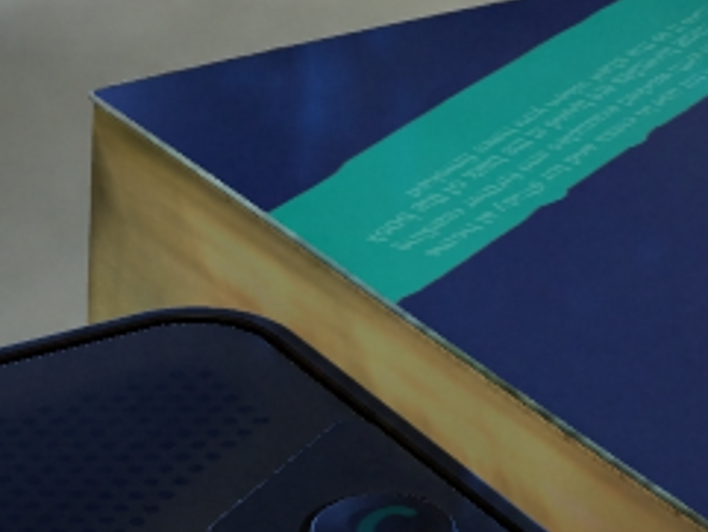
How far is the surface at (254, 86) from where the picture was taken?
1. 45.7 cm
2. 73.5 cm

1

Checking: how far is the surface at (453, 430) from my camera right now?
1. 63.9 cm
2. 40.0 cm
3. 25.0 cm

2

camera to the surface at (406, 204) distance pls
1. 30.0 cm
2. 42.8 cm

2

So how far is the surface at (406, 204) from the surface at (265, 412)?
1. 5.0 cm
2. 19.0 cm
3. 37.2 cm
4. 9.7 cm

4

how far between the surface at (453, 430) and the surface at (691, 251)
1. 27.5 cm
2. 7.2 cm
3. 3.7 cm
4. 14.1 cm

3

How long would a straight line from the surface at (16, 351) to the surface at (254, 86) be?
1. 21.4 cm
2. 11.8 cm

2

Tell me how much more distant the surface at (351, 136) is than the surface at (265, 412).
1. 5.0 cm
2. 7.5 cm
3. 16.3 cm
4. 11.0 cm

4

